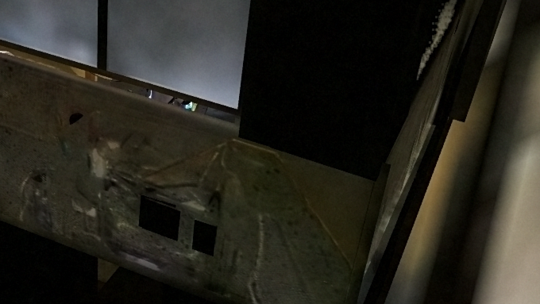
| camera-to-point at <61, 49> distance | 2.2 m |
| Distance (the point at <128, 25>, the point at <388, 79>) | 0.7 m |
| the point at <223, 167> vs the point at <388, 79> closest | the point at <388, 79> |
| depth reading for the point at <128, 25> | 2.1 m |
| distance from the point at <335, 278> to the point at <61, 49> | 1.0 m |
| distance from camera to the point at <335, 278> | 2.3 m |
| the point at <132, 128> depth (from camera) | 2.3 m |
